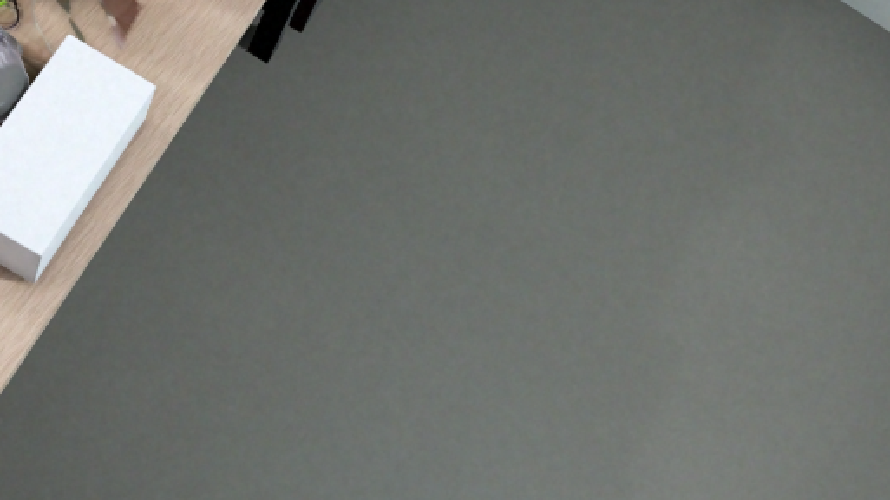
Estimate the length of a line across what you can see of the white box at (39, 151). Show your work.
Real size ≈ 11.1 cm
Edge pixels: (1, 126), (96, 190)
Size in pixels = √((96 - 1)² + (190 - 126)²) = 115 px
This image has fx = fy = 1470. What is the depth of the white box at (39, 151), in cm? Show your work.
Distance = focal length × real size / size in pixels = 1470 × 11.1 / 115 = 141.9 cm
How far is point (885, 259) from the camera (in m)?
2.74
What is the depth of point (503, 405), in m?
2.38
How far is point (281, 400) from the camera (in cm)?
226.1
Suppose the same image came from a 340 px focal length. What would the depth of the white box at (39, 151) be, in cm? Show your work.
Distance = focal length × real size / size in pixels = 340 × 11.1 / 115 = 32.8 cm
